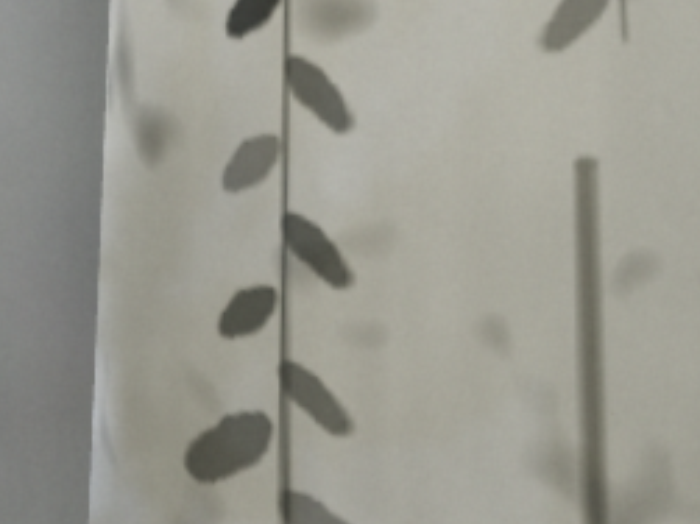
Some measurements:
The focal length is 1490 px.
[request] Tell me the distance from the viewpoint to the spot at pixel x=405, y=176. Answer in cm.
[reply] 10.0 cm
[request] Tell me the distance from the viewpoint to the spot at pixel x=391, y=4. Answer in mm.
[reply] 97 mm
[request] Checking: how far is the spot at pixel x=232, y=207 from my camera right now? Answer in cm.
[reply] 10.7 cm
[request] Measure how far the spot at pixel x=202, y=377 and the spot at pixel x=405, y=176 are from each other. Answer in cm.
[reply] 2.4 cm
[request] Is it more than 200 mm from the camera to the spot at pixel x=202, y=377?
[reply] no
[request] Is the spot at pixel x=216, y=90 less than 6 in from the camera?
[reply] yes
